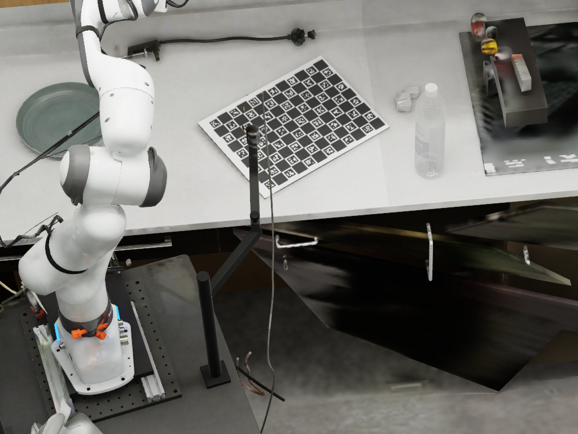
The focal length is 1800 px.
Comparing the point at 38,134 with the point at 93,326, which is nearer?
the point at 93,326

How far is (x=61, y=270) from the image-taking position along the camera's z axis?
3.79 m

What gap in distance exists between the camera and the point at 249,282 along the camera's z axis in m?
5.26

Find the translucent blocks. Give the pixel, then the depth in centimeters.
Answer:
(404, 99), 454.4 centimeters

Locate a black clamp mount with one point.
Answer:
(153, 48)

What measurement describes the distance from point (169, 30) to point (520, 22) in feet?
2.99

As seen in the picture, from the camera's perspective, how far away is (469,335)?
4.80 m

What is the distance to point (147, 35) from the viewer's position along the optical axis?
471.4cm

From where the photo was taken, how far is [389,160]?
4.45m

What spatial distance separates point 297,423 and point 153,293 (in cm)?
89.6

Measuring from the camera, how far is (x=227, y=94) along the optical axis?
4.62 metres

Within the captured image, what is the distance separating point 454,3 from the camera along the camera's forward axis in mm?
4711

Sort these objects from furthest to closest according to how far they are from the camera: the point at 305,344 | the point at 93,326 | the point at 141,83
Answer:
the point at 305,344 > the point at 93,326 > the point at 141,83

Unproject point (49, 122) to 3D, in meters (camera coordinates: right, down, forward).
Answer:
(-0.609, -0.240, 4.571)

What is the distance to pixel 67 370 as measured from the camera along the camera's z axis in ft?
13.37

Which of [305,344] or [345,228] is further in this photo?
[305,344]

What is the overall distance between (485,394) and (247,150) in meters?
1.08

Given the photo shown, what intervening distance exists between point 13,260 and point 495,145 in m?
1.23

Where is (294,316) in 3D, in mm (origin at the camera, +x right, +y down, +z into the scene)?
(16, 290, 5229)

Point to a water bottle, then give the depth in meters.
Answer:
(427, 151), 4.320 meters
